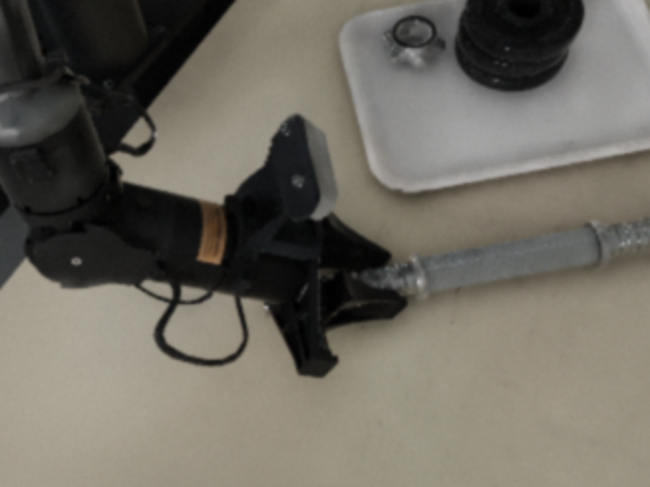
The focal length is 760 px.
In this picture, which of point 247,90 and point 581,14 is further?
point 247,90

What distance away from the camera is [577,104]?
25.29 inches

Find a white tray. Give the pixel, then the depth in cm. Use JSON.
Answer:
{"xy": [476, 126], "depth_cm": 63.8}

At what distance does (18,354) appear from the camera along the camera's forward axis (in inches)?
22.14

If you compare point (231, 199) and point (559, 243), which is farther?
point (559, 243)

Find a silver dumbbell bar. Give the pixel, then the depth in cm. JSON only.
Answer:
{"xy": [609, 241], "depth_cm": 54.5}

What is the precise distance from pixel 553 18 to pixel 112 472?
0.49 metres

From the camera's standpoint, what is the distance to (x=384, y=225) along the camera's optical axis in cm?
60.0

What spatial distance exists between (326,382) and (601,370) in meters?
0.19

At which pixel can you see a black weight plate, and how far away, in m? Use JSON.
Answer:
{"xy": [561, 24], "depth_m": 0.631}

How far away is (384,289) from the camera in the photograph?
0.54 m

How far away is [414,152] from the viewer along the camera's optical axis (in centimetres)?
62.8

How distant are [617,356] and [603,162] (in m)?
0.17

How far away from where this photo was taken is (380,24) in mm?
699

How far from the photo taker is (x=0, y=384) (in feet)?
1.81

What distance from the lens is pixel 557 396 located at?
20.58 inches

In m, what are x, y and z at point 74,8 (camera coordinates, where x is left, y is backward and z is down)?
(0.189, -0.573, -0.177)

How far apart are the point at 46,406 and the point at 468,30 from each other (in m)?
0.45

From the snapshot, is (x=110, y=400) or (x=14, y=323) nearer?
(x=110, y=400)

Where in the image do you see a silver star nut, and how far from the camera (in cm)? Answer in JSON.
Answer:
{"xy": [430, 38], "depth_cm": 66.5}

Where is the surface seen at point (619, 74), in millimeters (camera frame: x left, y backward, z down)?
(-244, -655, -140)
